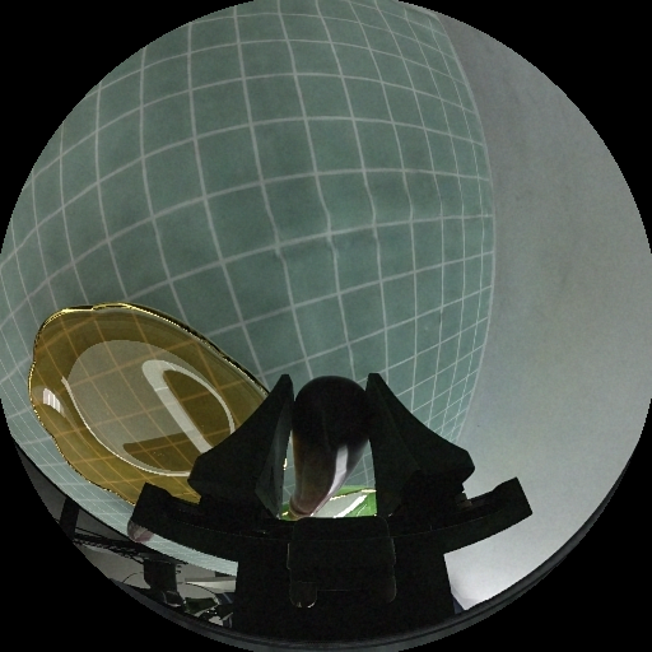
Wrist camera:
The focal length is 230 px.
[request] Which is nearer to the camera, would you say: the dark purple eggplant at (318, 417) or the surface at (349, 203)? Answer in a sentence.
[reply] Between the dark purple eggplant at (318, 417) and the surface at (349, 203), the lens is nearest to the dark purple eggplant at (318, 417).
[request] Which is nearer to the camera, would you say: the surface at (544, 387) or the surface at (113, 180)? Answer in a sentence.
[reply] Between the surface at (544, 387) and the surface at (113, 180), the lens is nearest to the surface at (113, 180).
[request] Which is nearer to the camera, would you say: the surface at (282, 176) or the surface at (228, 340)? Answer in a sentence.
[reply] Between the surface at (282, 176) and the surface at (228, 340), the lens is nearest to the surface at (282, 176).
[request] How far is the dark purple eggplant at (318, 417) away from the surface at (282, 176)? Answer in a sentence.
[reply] In the real scene, the dark purple eggplant at (318, 417) and the surface at (282, 176) are separated by 149 millimeters, point to point.
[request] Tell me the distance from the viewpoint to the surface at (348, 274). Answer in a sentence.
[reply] From the lens, the surface at (348, 274) is about 177 millimeters away.
